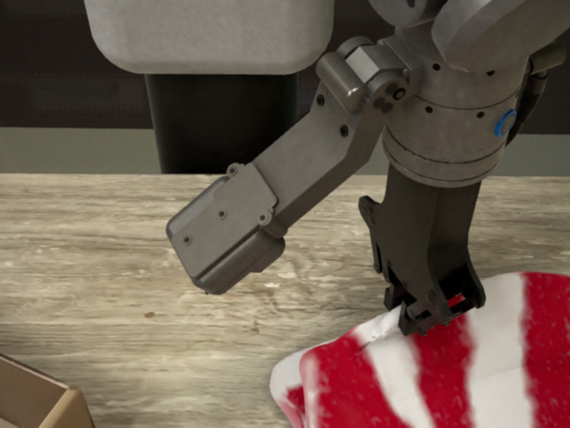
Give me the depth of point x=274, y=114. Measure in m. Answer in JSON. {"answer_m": 0.718}
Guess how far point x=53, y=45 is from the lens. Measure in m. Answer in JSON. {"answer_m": 2.169}
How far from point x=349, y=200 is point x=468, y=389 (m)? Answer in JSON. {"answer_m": 0.199}
